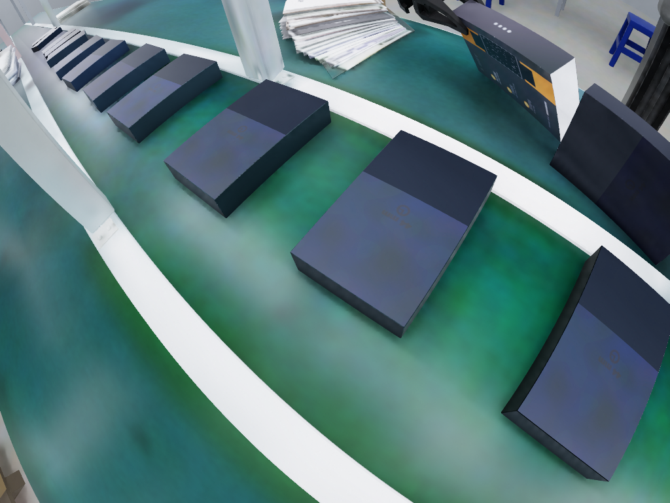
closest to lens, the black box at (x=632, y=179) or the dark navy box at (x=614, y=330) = The dark navy box
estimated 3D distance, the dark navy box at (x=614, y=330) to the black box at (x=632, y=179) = 6.0 inches
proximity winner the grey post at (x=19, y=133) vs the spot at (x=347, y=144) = The grey post at (x=19, y=133)
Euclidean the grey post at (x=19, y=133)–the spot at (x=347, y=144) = 13.9 inches
